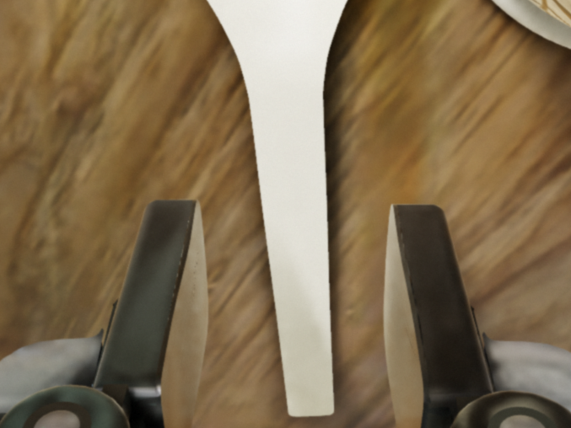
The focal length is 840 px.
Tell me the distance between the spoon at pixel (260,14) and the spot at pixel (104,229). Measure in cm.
Just about 5.8 centimeters.
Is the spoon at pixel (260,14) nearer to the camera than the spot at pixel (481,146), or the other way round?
The spoon at pixel (260,14), by the look of it.
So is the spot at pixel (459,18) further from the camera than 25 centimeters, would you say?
no
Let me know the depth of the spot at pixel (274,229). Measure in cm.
Looks like 15.5 centimeters.
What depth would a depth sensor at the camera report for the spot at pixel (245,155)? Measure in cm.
About 15.7 centimeters.
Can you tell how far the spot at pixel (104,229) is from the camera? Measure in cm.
The depth is 16.7 centimeters.
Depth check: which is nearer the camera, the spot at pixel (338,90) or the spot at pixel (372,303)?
The spot at pixel (338,90) is in front.
